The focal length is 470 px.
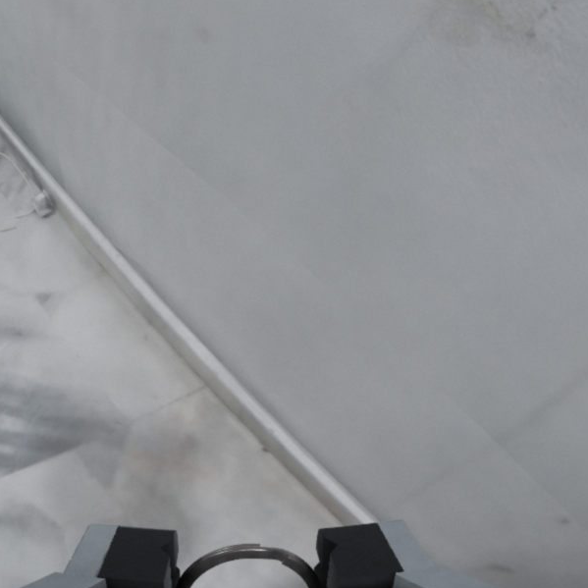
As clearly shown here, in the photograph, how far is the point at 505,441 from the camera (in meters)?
0.45

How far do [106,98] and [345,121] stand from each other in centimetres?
46.0

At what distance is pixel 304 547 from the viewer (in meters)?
0.81

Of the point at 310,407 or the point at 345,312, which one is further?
the point at 310,407

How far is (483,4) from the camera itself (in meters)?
0.24

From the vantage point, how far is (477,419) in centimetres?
46.6

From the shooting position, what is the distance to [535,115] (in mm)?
266

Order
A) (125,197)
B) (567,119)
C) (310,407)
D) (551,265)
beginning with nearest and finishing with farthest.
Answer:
(567,119) → (551,265) → (310,407) → (125,197)

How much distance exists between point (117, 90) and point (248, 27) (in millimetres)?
322

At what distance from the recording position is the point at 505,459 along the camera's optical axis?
18.28 inches

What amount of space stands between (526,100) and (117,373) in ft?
2.94

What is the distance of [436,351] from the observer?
1.509 ft

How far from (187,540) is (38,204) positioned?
894 millimetres

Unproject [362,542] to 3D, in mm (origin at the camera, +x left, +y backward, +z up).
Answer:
(-12, -67, -39)

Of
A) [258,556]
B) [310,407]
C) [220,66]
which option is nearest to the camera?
[258,556]

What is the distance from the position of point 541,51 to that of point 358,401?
48.2 centimetres

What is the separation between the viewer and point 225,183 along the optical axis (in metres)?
0.56

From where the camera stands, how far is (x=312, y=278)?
0.54 metres

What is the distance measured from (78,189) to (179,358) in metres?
0.46

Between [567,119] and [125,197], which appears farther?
[125,197]

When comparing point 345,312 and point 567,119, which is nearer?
point 567,119

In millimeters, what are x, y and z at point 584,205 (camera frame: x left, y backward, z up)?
(-197, -274, 56)

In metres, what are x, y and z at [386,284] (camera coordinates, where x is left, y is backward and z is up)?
(-0.091, -0.460, 0.009)
